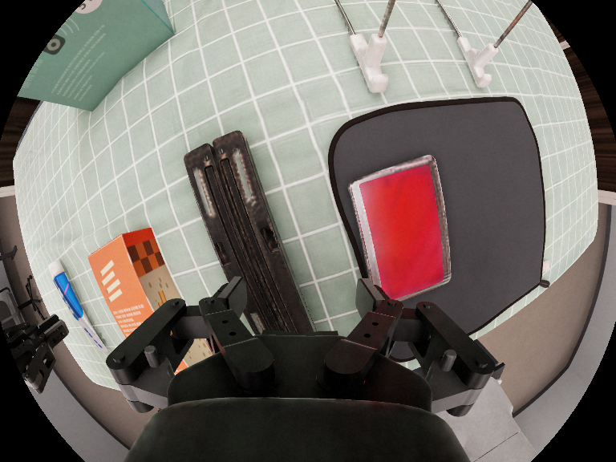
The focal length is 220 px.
From the viewpoint of this photo, the wire stand seen at (376, 84) is 6.2 inches away.
The image puts the black folded laptop stand seen at (228, 200) at a depth of 7.2 inches.
Looking through the camera, pixel (449, 344) is about 2.5 inches away.
